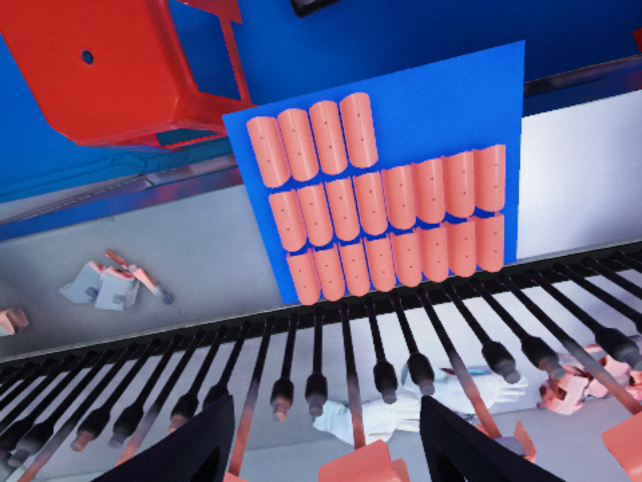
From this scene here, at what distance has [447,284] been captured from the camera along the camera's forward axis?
43.7 centimetres

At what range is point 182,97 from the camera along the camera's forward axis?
0.631 m

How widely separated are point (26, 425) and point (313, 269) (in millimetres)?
419

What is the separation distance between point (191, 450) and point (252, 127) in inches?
12.10

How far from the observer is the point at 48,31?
56.6 cm

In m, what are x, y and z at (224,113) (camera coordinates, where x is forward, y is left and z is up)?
(0.797, 0.257, 0.342)

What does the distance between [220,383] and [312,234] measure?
21.2 centimetres

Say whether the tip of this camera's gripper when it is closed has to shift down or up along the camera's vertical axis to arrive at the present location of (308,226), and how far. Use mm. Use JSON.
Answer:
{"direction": "up", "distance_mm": 76}

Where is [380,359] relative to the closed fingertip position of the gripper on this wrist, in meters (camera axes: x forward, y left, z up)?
(0.242, -0.068, -0.079)

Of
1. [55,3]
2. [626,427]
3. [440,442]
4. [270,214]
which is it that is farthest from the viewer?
[55,3]

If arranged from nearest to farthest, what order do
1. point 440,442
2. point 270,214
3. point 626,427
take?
point 440,442
point 626,427
point 270,214

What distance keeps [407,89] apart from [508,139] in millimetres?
137

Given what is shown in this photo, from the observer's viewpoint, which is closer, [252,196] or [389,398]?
[389,398]

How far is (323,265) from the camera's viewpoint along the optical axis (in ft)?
1.266

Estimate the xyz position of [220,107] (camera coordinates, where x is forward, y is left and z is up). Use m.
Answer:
(0.779, 0.262, 0.348)

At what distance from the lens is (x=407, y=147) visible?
0.356 meters

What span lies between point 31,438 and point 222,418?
17.53 inches

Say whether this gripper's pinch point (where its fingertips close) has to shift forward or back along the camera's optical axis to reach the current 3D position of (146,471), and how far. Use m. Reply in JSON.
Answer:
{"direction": "back", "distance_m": 0.045}

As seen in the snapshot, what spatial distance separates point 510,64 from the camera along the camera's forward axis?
0.320 meters

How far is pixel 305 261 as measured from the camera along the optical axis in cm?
38.7

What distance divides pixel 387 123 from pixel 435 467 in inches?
13.06

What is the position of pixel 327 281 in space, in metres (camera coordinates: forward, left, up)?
(0.395, -0.009, -0.054)

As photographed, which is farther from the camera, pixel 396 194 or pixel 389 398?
pixel 396 194

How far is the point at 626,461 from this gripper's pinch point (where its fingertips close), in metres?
0.277

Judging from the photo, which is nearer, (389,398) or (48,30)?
(389,398)

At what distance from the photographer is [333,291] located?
15.77 inches

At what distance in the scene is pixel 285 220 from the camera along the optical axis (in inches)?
14.23
